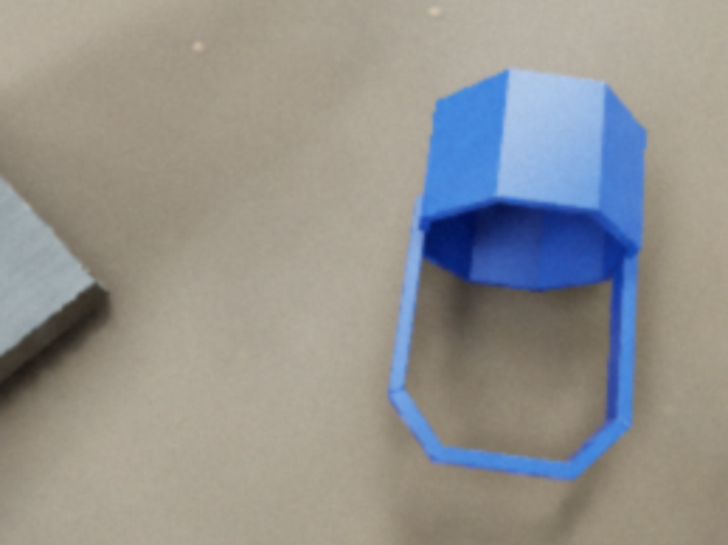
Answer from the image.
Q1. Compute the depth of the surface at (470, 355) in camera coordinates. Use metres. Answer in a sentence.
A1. It's 0.208 metres away.

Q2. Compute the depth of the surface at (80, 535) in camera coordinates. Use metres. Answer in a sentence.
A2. It's 0.192 metres away.

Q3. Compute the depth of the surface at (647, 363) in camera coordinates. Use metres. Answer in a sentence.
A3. It's 0.205 metres away.

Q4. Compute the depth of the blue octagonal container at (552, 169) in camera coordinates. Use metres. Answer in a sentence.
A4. It's 0.161 metres away.

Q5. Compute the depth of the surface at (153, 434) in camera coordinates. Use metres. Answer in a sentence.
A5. It's 0.202 metres away.

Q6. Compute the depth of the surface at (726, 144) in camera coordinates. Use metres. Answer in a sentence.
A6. It's 0.234 metres away.

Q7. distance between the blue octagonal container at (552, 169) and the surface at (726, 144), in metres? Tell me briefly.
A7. About 0.117 metres.

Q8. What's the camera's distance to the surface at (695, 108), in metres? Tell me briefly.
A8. About 0.240 metres.

